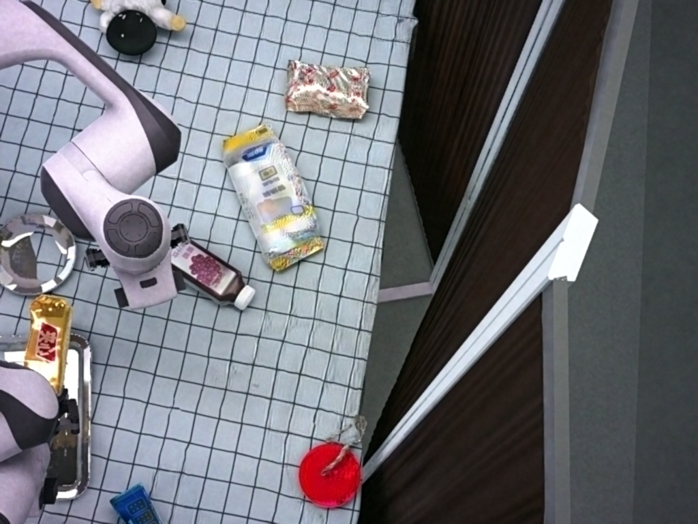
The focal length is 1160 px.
> From this vantage point, how far off is the red round disc at pixel (321, 468)? Tell me briefly.
1.72 meters from the camera.
> From this vantage point, how far off is the spot at pixel (21, 253)? Tell me briefly.
1.81 meters from the camera.
> From this vantage point, how far off is the blue snack box at pixel (126, 506)? Tell me briefly.
1.66 meters from the camera.
> From this vantage point, how far off is the plate at pixel (16, 250)? Tell me briefly.
1.81 meters from the camera.
